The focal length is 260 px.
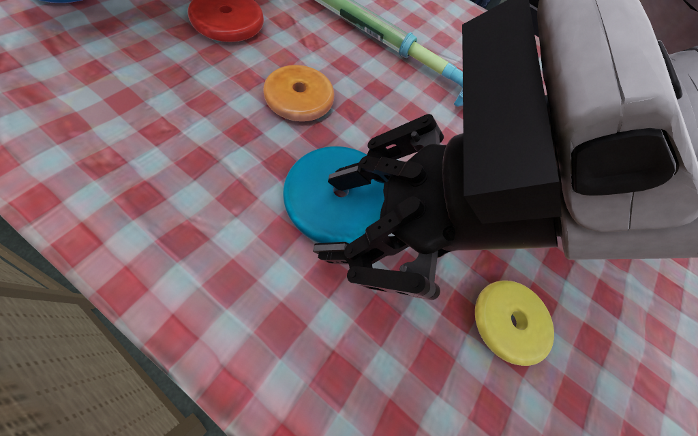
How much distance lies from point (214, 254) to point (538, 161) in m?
0.25

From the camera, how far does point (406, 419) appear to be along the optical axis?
0.21m

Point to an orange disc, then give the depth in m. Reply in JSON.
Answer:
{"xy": [308, 100], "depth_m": 0.313}

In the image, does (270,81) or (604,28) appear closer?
(604,28)

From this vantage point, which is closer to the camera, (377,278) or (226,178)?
(377,278)

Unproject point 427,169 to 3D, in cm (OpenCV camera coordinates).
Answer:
(5.5, -3.4, 18.2)

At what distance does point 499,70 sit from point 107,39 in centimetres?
46.3

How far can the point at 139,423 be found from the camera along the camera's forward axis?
1.933ft

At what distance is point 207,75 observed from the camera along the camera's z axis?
0.33 metres

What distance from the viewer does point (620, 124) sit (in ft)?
0.22

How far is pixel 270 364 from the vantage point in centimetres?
21.0

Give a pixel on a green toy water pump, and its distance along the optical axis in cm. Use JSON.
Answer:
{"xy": [392, 36], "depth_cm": 37.5}

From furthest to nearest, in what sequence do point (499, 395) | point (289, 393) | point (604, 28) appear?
1. point (499, 395)
2. point (289, 393)
3. point (604, 28)

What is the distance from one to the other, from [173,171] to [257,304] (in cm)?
16.6

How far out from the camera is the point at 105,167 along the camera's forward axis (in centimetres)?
25.9

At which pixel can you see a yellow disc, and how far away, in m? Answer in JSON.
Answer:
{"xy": [491, 299], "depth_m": 0.247}

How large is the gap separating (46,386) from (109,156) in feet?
1.79

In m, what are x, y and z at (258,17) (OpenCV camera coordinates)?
(-0.127, -0.279, 0.360)

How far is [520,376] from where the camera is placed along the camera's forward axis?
9.49 inches

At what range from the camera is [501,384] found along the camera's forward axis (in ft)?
0.77
